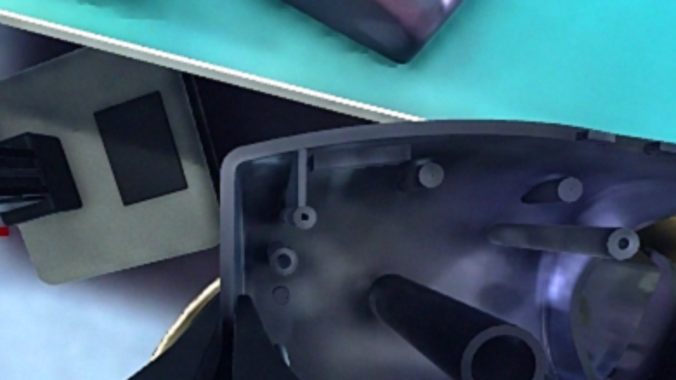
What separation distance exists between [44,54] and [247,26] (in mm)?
981

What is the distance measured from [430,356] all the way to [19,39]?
3.859 ft

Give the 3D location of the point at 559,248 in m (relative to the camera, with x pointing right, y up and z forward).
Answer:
(0.058, -0.019, 0.109)

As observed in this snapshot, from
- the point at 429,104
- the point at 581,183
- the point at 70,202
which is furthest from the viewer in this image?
the point at 70,202

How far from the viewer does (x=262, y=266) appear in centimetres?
11.1

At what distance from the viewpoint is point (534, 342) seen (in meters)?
0.077

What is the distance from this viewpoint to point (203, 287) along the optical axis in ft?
2.703

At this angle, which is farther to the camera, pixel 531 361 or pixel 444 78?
pixel 444 78

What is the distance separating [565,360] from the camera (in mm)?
131

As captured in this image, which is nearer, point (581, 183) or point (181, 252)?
point (581, 183)

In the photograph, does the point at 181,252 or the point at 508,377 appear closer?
the point at 508,377

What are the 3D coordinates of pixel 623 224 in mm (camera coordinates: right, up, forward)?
(79, -13, 122)

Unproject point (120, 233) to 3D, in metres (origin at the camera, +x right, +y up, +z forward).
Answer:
(-0.480, -0.093, 0.595)

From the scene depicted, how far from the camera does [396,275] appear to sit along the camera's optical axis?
0.420 feet

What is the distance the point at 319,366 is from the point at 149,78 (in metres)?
0.675

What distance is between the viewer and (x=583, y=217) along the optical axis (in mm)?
133

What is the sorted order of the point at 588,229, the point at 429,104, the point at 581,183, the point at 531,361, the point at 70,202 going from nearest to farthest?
the point at 531,361 → the point at 588,229 → the point at 581,183 → the point at 429,104 → the point at 70,202

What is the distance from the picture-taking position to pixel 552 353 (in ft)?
0.445

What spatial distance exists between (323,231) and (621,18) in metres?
0.163

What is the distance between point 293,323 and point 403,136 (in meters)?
0.076

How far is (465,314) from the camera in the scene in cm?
8.3

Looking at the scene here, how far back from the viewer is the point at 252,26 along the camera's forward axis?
0.541ft

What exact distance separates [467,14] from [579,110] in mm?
67
